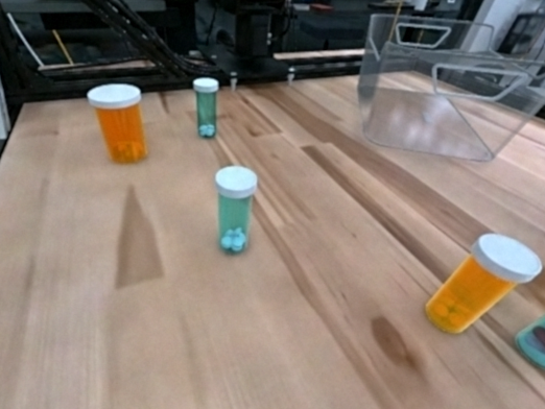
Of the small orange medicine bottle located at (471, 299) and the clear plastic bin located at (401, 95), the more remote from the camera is the clear plastic bin.
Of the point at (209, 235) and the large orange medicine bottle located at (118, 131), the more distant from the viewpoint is the large orange medicine bottle located at (118, 131).
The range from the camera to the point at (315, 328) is 17.8cm.
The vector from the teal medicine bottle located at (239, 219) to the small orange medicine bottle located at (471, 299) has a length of 13.6cm.
